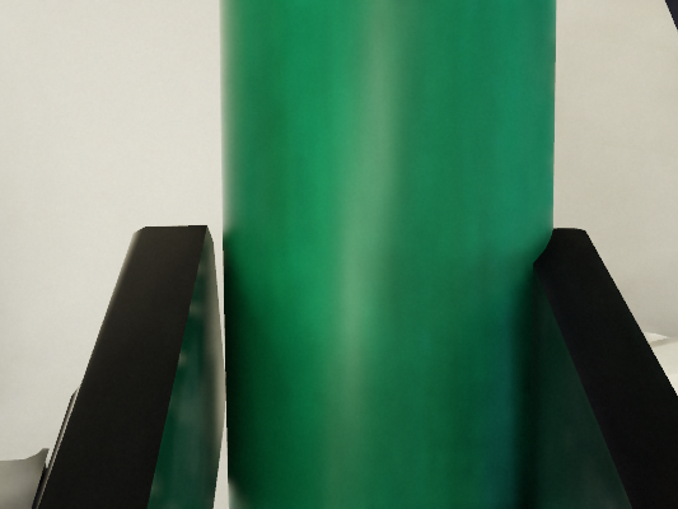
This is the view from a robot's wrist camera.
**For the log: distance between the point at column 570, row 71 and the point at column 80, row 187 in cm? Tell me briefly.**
Around 12.1 cm.

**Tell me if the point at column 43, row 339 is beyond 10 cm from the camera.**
Yep

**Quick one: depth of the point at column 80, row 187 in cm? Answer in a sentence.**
It's 19.9 cm away.

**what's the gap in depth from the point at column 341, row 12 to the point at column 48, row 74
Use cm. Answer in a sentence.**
It's 12.7 cm farther away.

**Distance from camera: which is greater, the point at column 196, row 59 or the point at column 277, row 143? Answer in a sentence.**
That's the point at column 196, row 59.

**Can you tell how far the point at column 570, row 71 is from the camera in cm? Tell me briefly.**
Somewhere near 21.3 cm.

